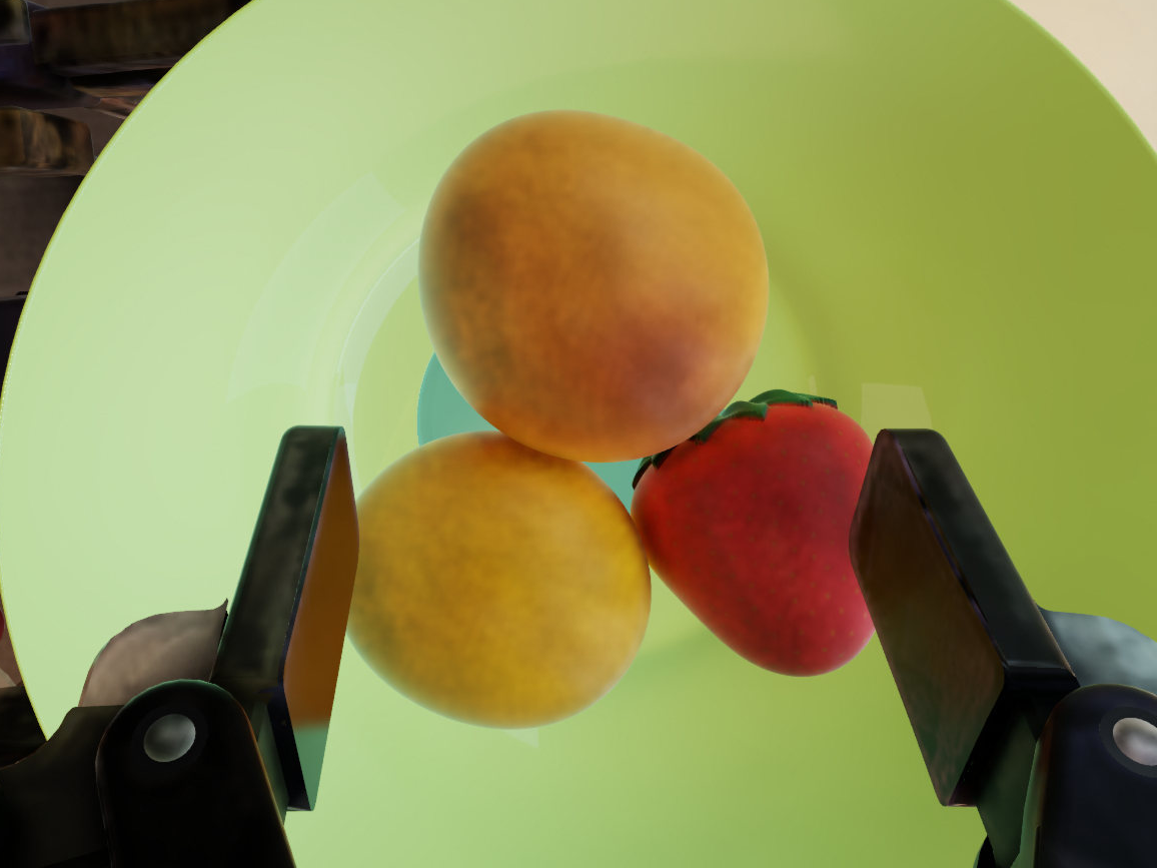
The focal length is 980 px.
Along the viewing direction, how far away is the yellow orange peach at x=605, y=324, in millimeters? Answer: Maybe 138 mm.
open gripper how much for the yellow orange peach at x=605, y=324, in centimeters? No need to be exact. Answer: Around 6 cm, I'd say.
